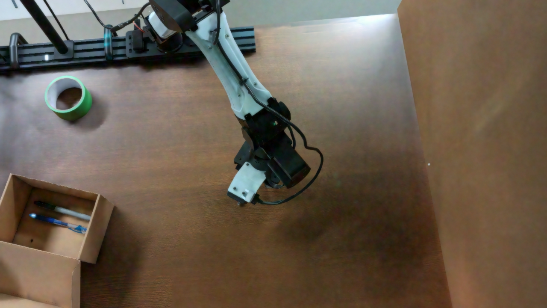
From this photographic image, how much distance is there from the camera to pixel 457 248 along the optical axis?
1079mm

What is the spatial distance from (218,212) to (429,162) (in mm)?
477

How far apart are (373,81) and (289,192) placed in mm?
334

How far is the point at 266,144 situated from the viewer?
0.974 metres

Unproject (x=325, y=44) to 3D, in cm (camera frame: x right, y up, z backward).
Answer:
(12.6, 26.2, -129.8)

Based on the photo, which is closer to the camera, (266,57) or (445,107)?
(445,107)

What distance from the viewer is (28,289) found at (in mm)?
1096

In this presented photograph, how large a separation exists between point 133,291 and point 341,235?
45.4 centimetres

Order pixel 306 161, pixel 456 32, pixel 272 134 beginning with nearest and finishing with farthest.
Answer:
pixel 272 134
pixel 456 32
pixel 306 161

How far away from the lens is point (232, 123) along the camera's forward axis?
1.237 metres

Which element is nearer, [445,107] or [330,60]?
[445,107]

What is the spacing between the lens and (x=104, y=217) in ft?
3.724

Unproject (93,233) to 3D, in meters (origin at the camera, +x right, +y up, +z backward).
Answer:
(-0.363, -0.161, -1.089)

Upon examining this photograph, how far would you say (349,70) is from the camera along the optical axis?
1.278 m

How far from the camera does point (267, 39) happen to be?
130.1 cm

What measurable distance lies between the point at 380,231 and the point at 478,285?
23.7 centimetres

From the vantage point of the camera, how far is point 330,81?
4.165 feet
